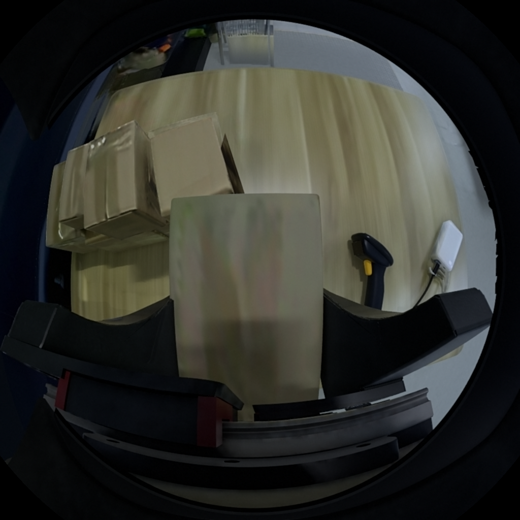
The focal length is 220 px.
the dark barcode scanner at [381, 259] z-depth (inches):
14.1
lateral correction for the dark barcode scanner at [381, 259]:
right
